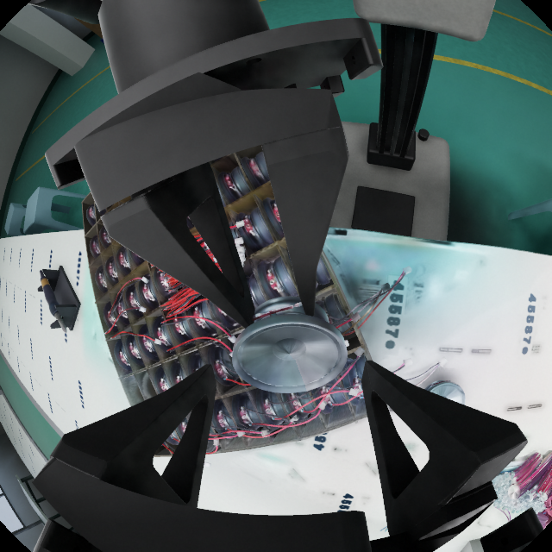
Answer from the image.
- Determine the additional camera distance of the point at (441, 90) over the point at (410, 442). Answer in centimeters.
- 61.7 centimetres
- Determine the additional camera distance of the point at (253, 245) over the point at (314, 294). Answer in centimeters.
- 15.7 centimetres
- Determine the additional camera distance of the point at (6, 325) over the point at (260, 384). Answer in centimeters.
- 54.9 centimetres
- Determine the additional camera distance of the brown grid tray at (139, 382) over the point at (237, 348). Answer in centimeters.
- 17.9 centimetres
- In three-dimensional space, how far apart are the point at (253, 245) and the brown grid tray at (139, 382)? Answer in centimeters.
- 24.0 centimetres
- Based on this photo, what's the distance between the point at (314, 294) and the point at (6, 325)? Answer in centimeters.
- 139.6 centimetres
